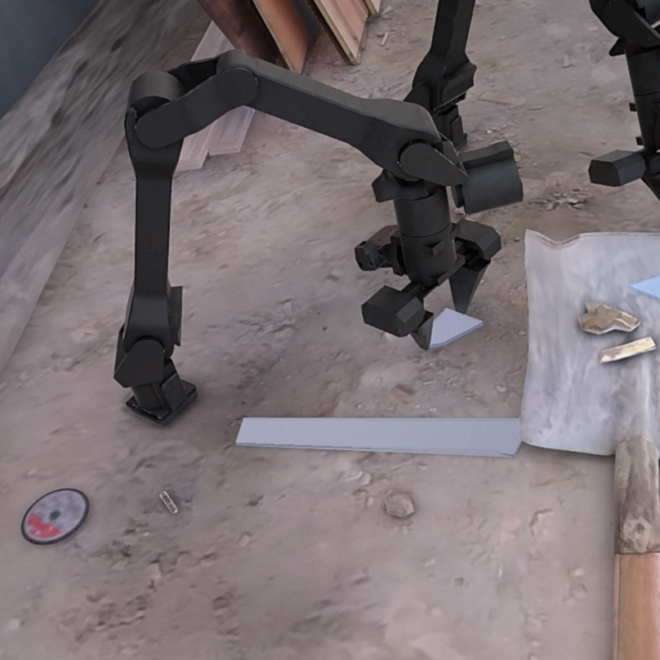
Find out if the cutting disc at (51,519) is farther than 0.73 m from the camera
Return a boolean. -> true
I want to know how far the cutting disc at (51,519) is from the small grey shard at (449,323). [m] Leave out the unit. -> 0.506
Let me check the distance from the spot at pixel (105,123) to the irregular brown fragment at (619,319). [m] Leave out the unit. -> 1.053
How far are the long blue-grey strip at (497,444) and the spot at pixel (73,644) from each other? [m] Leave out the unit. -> 0.464
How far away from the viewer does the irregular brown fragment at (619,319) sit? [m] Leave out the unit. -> 0.949
